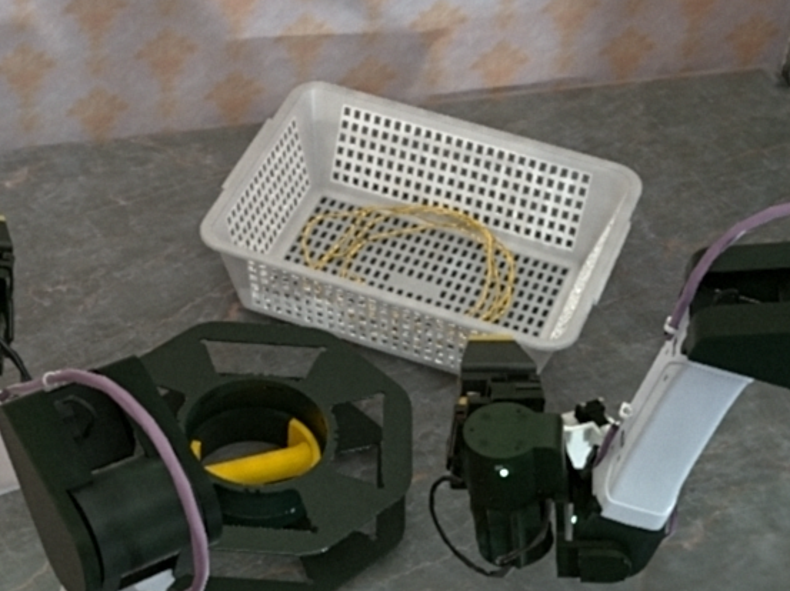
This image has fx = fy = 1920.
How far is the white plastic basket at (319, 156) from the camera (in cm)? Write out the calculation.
Actual span ~ 35.7 cm
Edges: (225, 179), (604, 287)
Span in the image = sqrt((604 - 225)**2 + (287 - 179)**2) = 394 px
Distance from the camera = focal length * actual span / span in the image = 1920 * 35.7 / 394 = 174.0 cm
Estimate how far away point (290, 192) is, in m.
1.864
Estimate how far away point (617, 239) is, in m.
1.721
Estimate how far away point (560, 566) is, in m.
1.416
